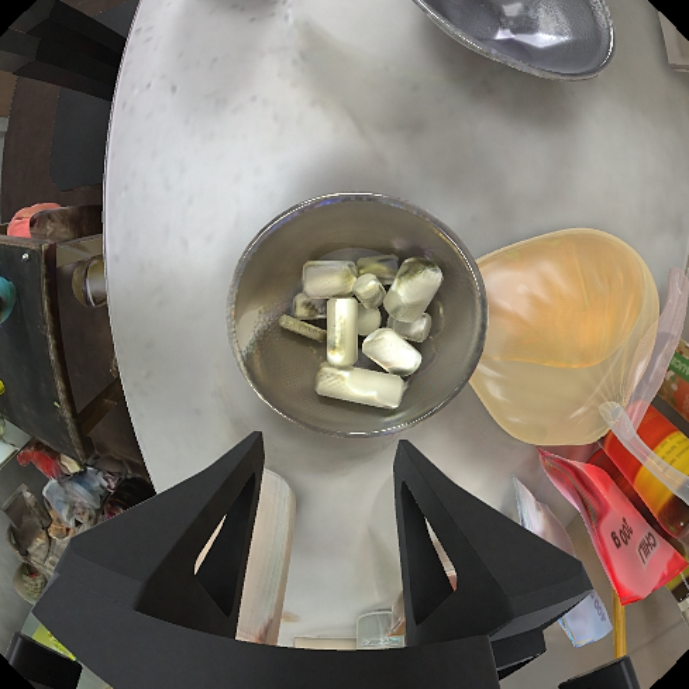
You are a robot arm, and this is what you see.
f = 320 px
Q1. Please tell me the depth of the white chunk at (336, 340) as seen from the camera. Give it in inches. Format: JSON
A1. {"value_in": 7.4}

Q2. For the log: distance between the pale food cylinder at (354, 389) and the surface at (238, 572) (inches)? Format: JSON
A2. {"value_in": 5.1}

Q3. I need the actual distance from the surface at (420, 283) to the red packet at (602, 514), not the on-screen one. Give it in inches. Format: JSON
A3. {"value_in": 8.7}

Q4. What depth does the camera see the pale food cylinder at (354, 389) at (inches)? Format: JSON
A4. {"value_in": 7.5}

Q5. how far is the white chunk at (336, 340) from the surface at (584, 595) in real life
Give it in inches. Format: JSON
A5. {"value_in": 6.7}

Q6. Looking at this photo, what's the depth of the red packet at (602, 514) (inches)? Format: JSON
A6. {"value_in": 6.2}

